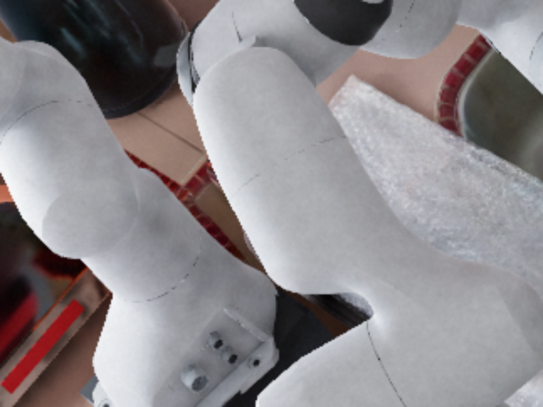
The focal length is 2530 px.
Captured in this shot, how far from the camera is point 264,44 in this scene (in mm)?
2105

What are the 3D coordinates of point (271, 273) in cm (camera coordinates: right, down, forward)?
(0.0, 5.6, 204.7)

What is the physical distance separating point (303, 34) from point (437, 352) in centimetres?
29.6

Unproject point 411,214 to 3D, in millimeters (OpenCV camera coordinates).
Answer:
(142, 11, 2588)

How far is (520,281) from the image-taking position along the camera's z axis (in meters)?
2.01

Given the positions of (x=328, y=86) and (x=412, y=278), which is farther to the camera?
(x=328, y=86)

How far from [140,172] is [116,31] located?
0.44 m

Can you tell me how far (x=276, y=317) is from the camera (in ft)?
8.47

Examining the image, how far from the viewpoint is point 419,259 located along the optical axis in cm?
200.9

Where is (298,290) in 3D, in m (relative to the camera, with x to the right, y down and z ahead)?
(0.022, 0.070, 2.049)

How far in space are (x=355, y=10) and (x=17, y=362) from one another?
3.203ft

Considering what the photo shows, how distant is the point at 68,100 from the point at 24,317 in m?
0.62

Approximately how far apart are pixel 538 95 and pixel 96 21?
487 millimetres

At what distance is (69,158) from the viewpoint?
2.29 m

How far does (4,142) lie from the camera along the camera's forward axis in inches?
92.44

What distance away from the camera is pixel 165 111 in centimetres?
284.9

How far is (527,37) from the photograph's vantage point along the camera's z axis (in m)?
2.42

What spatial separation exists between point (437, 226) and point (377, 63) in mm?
253

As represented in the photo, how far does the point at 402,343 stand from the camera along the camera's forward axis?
1.99 meters
